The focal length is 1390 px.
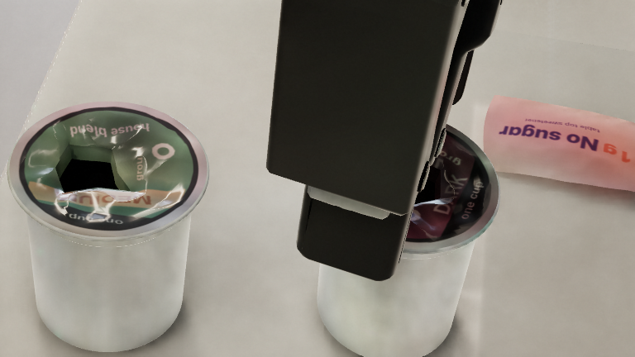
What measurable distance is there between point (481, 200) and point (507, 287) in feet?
0.169

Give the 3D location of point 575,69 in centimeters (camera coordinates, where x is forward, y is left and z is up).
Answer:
(44.1, -8.2, 3.5)

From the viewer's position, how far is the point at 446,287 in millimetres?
332

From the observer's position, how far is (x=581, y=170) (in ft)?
1.316

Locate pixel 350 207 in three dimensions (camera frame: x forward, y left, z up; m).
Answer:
(0.268, -0.006, -0.006)

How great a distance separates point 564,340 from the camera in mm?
358

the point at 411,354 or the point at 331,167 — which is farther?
the point at 411,354

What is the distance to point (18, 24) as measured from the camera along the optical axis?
5.888 ft

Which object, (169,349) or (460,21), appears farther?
(169,349)

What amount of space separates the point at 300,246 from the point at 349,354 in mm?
60

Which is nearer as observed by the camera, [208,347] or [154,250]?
[154,250]

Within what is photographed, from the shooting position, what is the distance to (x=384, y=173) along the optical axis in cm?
23.8

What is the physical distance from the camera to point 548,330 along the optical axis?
0.360 metres

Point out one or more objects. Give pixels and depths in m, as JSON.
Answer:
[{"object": "coffee pod", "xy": [94, 158], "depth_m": 0.331}, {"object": "pink packet", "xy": [525, 140], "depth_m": 0.408}]

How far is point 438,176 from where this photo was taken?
0.335 metres

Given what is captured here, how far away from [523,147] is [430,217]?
0.093 metres

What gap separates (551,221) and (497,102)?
50mm

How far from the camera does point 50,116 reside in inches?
13.06
